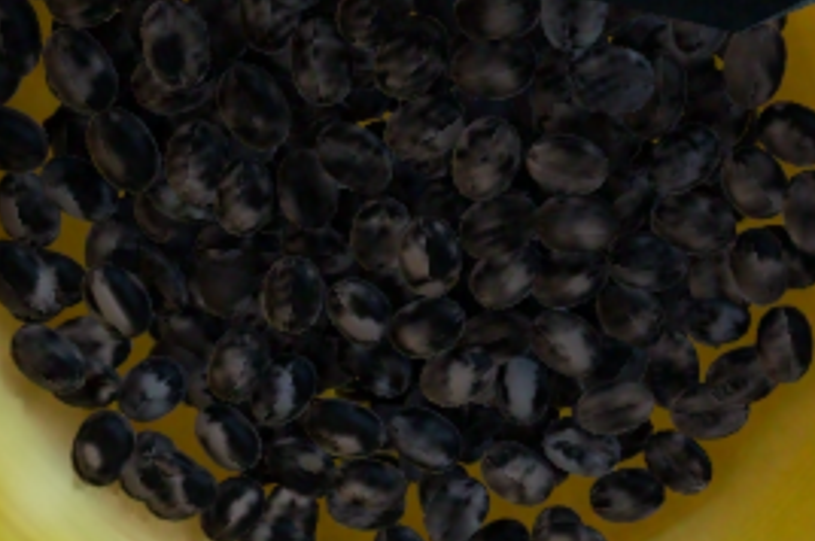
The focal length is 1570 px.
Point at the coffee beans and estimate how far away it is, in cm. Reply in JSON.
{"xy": [494, 189], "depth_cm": 20.3}
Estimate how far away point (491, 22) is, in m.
0.195
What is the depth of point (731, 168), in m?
0.204
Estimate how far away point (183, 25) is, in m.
0.194
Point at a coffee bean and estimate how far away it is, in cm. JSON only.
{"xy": [95, 205], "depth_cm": 20.5}
